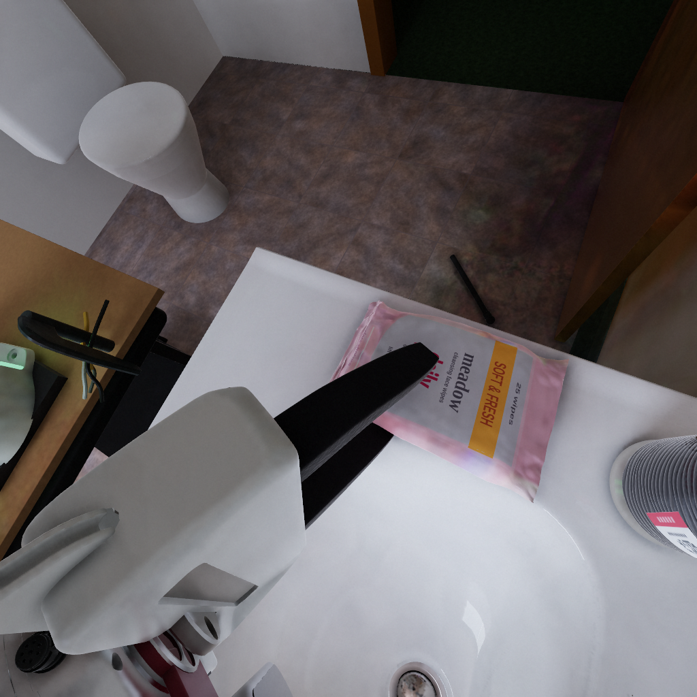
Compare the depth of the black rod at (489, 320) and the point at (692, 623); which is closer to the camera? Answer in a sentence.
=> When the black rod at (489, 320) and the point at (692, 623) are compared by distance to the camera, the closer is the point at (692, 623).
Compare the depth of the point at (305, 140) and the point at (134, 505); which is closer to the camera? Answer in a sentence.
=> When the point at (305, 140) and the point at (134, 505) are compared by distance to the camera, the closer is the point at (134, 505).
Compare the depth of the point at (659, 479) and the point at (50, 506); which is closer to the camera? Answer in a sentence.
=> When the point at (659, 479) and the point at (50, 506) are compared by distance to the camera, the closer is the point at (50, 506).
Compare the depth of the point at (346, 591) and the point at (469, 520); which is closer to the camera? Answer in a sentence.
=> When the point at (346, 591) and the point at (469, 520) are compared by distance to the camera, the closer is the point at (469, 520).
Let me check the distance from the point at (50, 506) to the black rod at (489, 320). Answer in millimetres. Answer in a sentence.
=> The distance from the point at (50, 506) to the black rod at (489, 320) is 1126 millimetres.
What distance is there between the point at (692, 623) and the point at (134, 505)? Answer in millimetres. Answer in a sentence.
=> The point at (692, 623) and the point at (134, 505) sit about 293 millimetres from each other.
